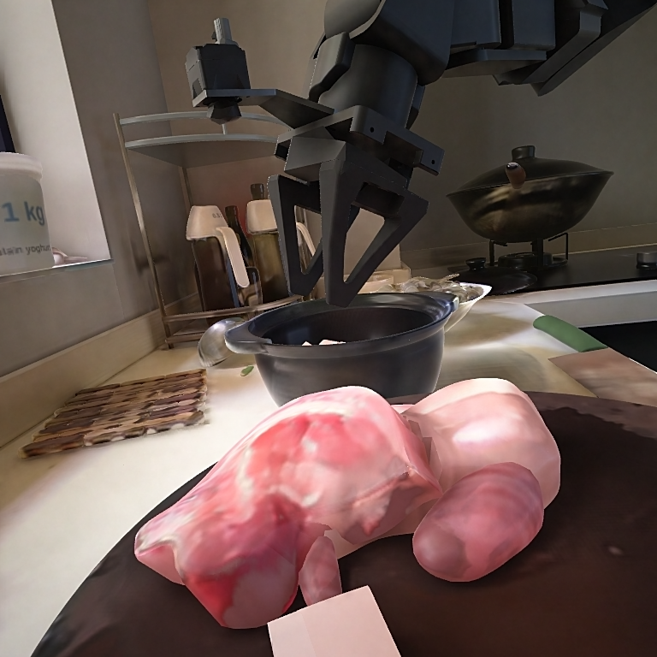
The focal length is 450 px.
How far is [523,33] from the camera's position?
0.322 metres

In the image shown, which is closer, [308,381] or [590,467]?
[590,467]

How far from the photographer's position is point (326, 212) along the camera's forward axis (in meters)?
0.246

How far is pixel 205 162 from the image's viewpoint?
2.731ft

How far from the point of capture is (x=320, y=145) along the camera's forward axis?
255 mm

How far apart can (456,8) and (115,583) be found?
343mm

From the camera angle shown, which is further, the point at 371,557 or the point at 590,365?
the point at 590,365

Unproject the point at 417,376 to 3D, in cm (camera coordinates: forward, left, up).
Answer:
(34.0, -6.8, -3.7)

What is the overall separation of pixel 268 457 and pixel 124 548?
0.241ft

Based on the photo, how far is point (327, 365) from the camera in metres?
0.320

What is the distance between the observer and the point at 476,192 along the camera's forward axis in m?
0.911

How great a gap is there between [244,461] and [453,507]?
0.277 ft

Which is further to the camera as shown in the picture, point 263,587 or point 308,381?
point 308,381

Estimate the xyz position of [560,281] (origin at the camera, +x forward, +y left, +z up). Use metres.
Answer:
(0.811, -0.422, 0.085)

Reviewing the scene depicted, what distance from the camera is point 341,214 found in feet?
0.793

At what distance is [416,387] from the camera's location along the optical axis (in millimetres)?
343

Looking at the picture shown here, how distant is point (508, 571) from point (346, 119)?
0.702 ft
